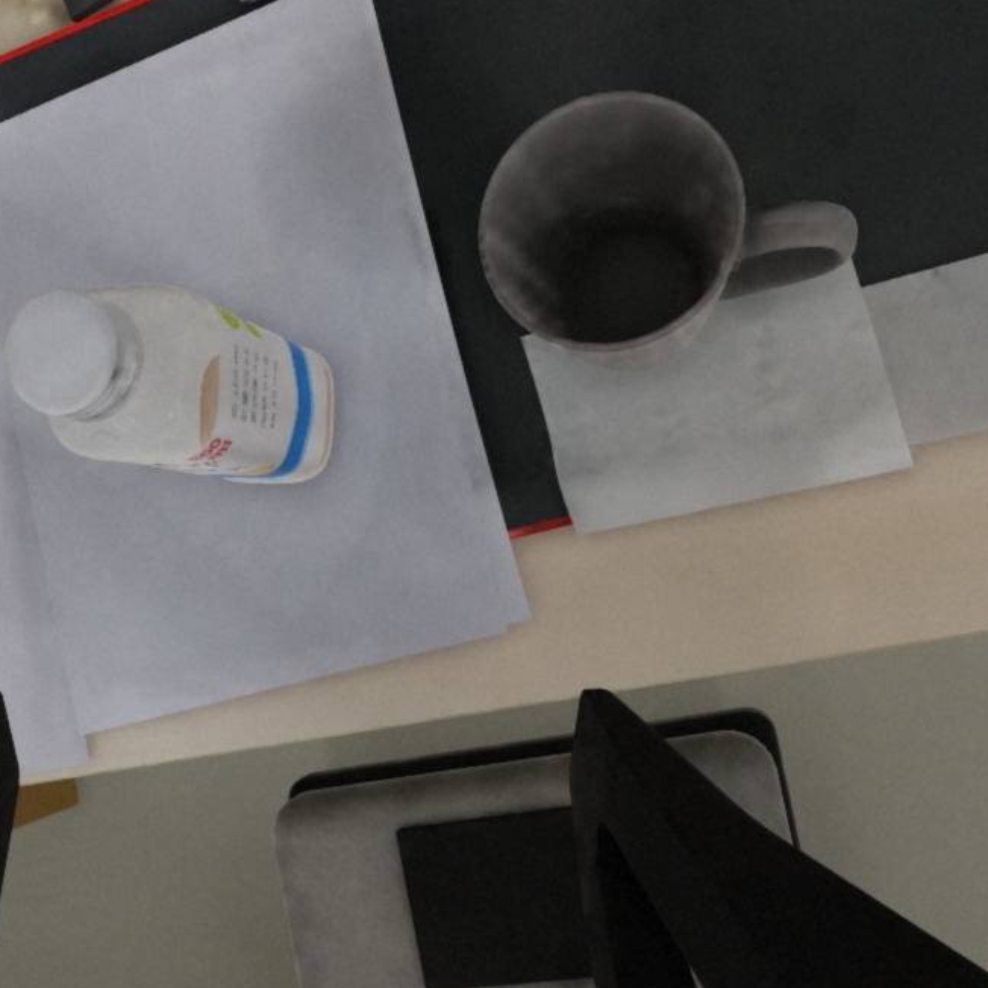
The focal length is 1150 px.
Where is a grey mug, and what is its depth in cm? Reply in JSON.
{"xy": [659, 190], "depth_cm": 42.8}
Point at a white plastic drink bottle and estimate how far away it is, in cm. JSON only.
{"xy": [272, 403], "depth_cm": 43.1}
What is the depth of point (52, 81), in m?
0.549
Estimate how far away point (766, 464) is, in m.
0.450
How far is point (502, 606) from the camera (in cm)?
48.4
